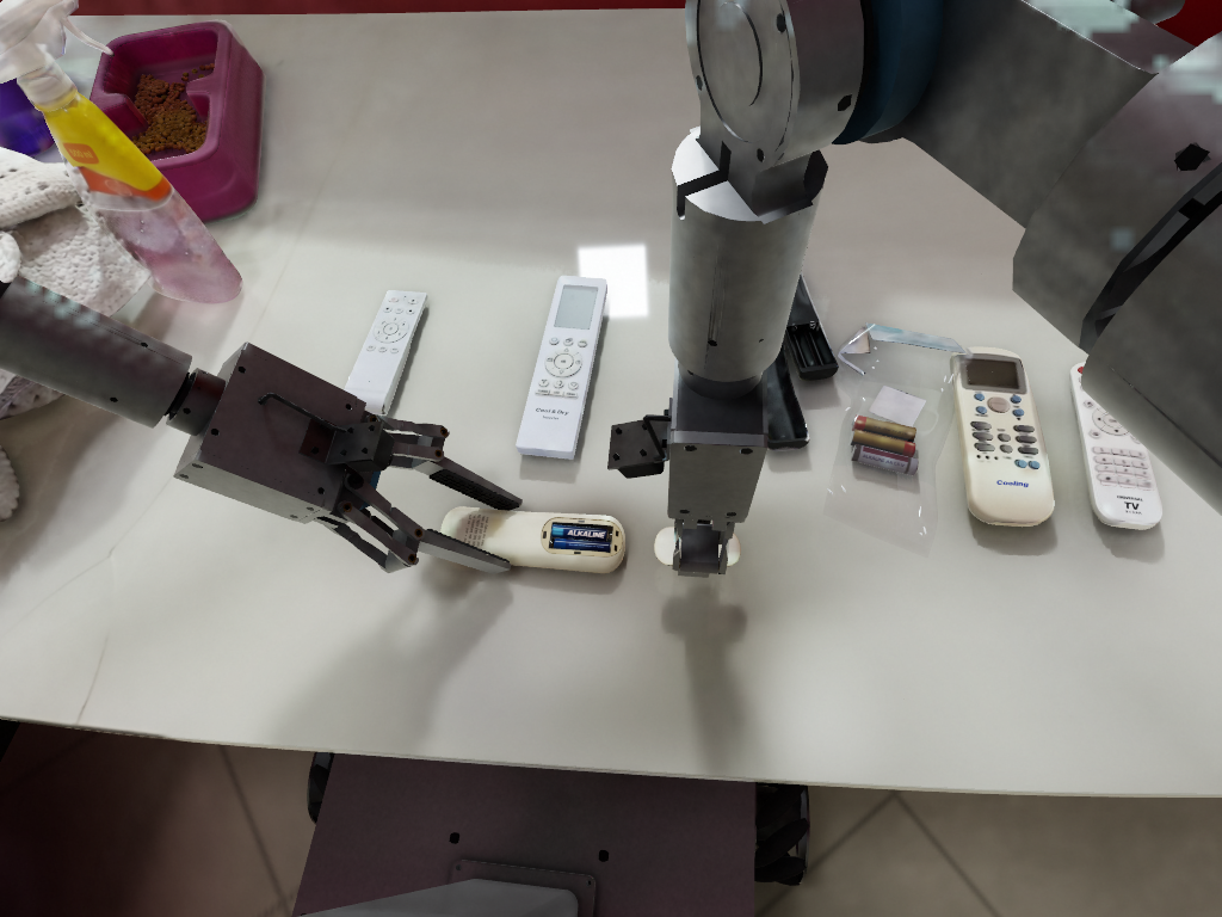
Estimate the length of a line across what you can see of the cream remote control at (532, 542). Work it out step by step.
Actual size ≈ 4.3 cm
Edges: (531, 566), (534, 512)
Size in the image = √((534 - 531)² + (566 - 512)²) = 54 px
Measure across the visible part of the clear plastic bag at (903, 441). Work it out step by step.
Actual size ≈ 8.0 cm
Edges: (840, 430), (942, 448)
Size in the image = √((942 - 840)² + (448 - 430)²) = 104 px
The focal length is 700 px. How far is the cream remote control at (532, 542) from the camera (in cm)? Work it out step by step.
Distance = focal length · actual size / size in the image = 700 · 4.3 / 54 = 55.7 cm
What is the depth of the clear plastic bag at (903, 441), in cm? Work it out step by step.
Distance = focal length · actual size / size in the image = 700 · 8.0 / 104 = 53.8 cm
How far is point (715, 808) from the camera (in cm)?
87.3
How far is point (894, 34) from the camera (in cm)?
16.4
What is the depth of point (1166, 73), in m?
0.12
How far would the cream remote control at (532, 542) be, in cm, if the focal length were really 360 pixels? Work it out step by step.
Distance = focal length · actual size / size in the image = 360 · 4.3 / 54 = 28.7 cm
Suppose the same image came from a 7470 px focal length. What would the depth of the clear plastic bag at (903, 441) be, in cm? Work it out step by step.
Distance = focal length · actual size / size in the image = 7470 · 8.0 / 104 = 574.6 cm
